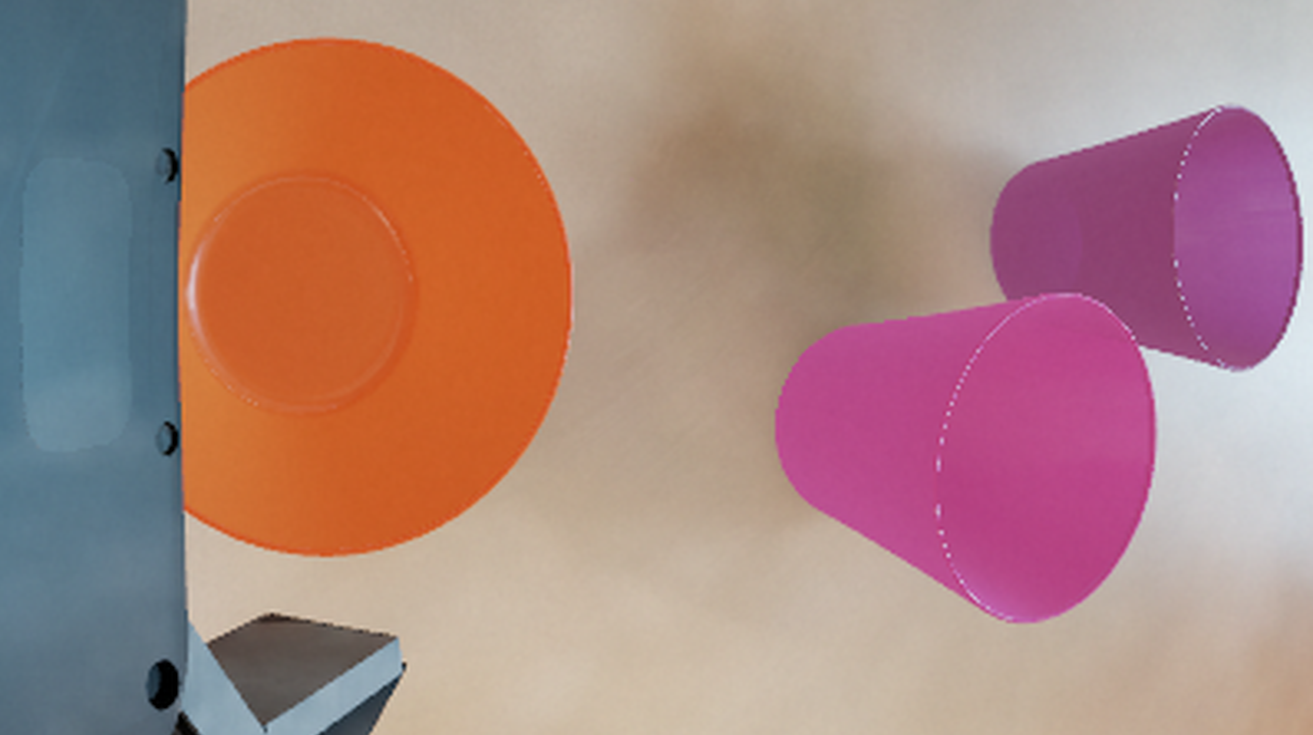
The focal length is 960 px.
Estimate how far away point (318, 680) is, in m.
0.115
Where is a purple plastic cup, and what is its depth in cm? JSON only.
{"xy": [1222, 232], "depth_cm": 30.4}
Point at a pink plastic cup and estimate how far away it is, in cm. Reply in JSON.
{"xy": [875, 443], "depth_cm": 21.8}
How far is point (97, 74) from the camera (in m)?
0.061
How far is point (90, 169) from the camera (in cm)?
6.2
